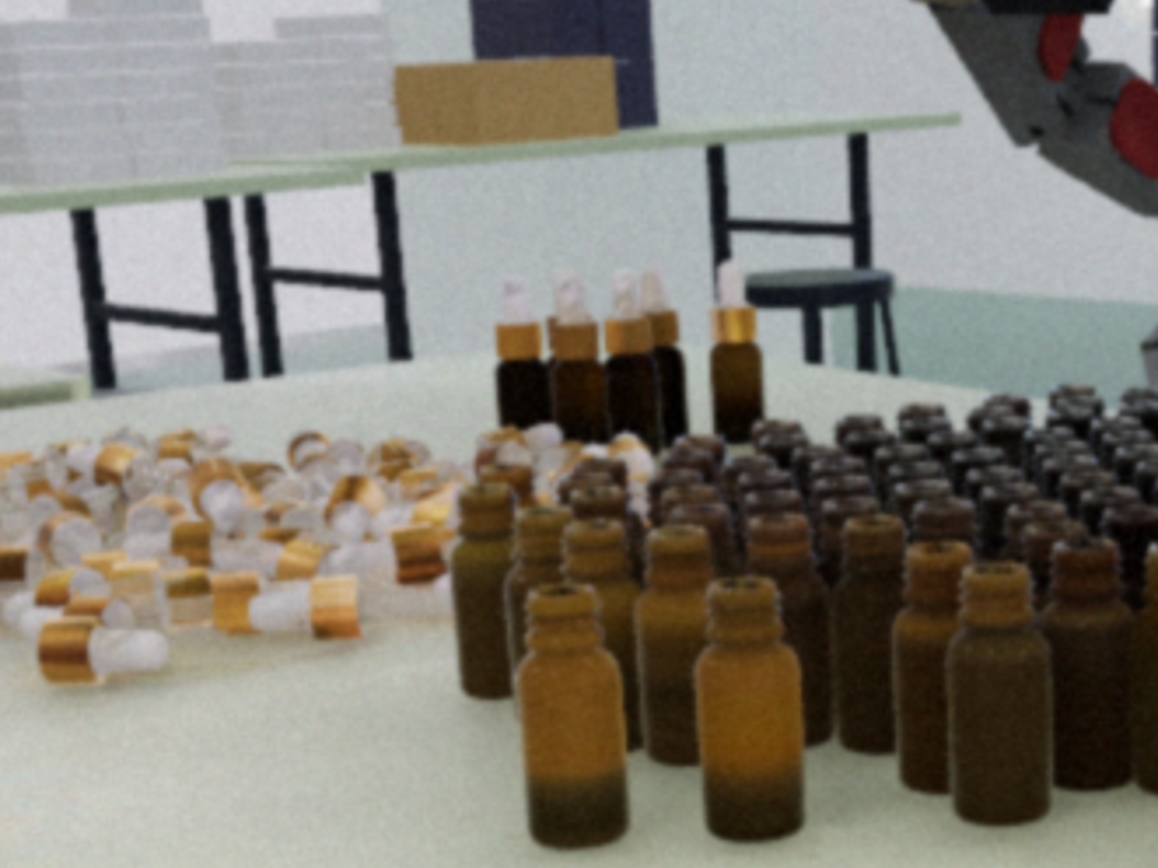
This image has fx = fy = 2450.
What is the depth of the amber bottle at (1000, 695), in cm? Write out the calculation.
Actual size ≈ 6.0 cm
Opposite edges: (1000, 564), (1000, 825)
Size in the image = 825 - 564 = 261 px
Distance = focal length × actual size / size in the image = 2450 × 6.0 / 261 = 56.3 cm
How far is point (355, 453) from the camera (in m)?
1.02
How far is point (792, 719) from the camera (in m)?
0.55
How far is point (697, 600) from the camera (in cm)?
60.6
